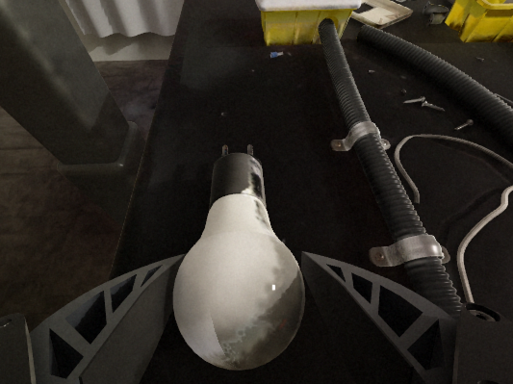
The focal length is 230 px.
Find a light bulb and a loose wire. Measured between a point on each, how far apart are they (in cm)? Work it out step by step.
Light bulb: pixel (217, 287), depth ≈ 8.3 cm
Loose wire: pixel (492, 153), depth ≈ 19.9 cm
Offset across the image ≈ 22.9 cm
Depth offset = 19.9 − 8.3 = 11.6 cm
Total distance = √(offset across the image² + depth offset²) = √(22.9² + 11.6²) = 25.7 cm
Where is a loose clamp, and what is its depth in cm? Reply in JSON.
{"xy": [440, 11], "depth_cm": 33.0}
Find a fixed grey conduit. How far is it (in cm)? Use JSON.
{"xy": [401, 210], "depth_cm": 15.6}
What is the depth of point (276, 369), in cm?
12.8
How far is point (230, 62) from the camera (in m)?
0.28
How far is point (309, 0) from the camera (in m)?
0.26
